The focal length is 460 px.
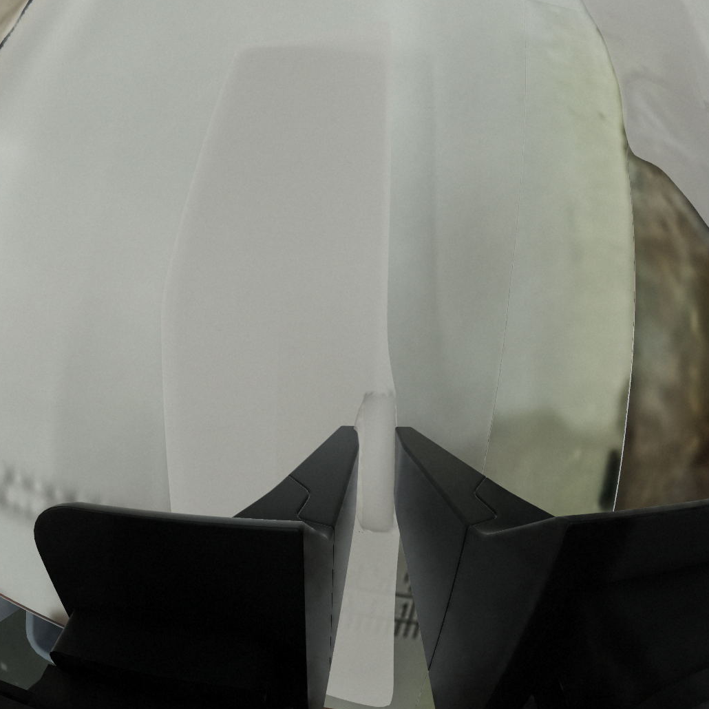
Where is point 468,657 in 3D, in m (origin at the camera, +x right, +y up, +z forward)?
(0.017, -0.043, 0.055)

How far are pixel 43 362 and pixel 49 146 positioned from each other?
0.314 feet

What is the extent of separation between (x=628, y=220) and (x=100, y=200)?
7.93 inches

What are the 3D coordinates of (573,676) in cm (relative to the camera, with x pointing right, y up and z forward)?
(2.3, -3.2, 3.4)

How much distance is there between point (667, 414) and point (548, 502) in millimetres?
58

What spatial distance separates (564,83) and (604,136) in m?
0.029

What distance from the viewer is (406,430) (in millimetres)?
105

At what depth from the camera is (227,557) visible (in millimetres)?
36

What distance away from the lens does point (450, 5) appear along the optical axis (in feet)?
0.546

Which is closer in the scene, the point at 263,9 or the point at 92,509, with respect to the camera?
the point at 92,509

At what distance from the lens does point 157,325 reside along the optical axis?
141mm

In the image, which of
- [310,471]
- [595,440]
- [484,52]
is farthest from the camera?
[484,52]

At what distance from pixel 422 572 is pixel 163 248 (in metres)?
0.129

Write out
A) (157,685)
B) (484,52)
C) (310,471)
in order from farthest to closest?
(484,52), (310,471), (157,685)

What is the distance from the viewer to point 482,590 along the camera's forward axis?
0.173ft

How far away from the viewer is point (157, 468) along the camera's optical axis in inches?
5.27

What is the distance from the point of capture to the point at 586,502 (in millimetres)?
136

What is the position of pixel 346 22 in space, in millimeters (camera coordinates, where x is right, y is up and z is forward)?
(-1, 144, 162)

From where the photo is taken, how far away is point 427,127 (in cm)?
15.4

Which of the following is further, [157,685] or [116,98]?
[116,98]

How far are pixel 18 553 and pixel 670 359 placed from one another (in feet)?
0.838

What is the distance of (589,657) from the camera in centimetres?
3.3
